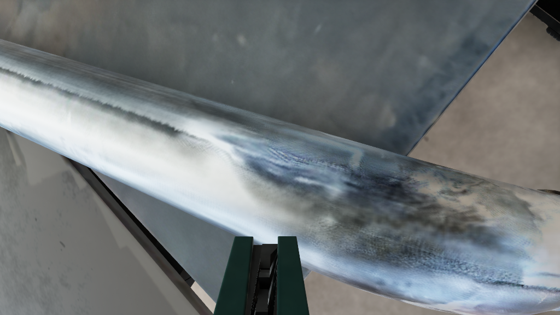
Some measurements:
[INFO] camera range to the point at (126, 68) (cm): 45.9
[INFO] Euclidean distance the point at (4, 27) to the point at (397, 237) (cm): 59.9
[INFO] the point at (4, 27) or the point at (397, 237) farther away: point at (4, 27)
